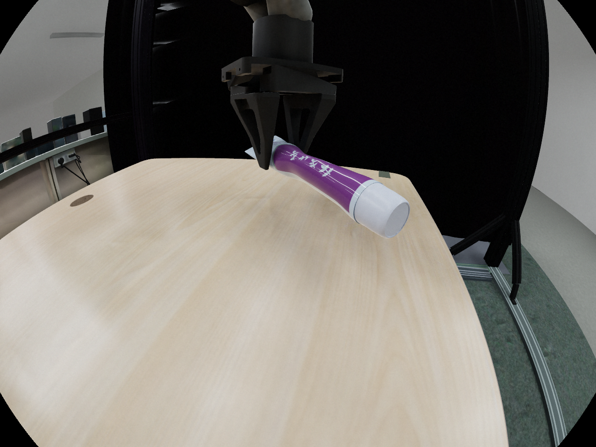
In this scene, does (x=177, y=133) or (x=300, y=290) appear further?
(x=177, y=133)

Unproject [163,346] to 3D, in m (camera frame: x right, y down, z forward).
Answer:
(-0.072, 0.066, 0.101)

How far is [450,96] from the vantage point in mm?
1003

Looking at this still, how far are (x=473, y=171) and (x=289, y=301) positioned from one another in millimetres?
1529

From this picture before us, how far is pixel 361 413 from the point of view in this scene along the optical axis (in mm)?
76

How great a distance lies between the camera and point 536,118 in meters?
0.605

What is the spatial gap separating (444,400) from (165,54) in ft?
6.102

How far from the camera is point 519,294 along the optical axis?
0.815 metres

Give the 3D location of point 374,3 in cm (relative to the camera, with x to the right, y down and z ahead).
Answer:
(42.5, -121.7, 85.6)

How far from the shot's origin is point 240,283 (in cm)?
15.0

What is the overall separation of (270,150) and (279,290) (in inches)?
4.92

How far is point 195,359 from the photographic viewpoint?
0.098m

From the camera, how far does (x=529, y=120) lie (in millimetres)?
651

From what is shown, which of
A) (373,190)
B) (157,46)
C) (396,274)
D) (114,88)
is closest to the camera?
(373,190)

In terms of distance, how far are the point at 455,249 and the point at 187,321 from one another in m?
1.313

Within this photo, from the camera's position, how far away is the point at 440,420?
66 millimetres

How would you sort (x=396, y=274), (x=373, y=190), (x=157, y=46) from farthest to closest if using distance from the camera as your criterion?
(x=157, y=46), (x=396, y=274), (x=373, y=190)

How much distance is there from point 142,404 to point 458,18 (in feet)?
5.694

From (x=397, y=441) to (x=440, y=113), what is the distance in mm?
1447

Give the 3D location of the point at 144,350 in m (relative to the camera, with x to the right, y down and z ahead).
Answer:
(-0.083, 0.069, 0.096)

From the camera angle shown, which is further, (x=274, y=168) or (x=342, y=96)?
(x=342, y=96)

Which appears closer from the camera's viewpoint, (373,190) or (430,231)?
(373,190)

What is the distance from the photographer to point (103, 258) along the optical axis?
0.160 m
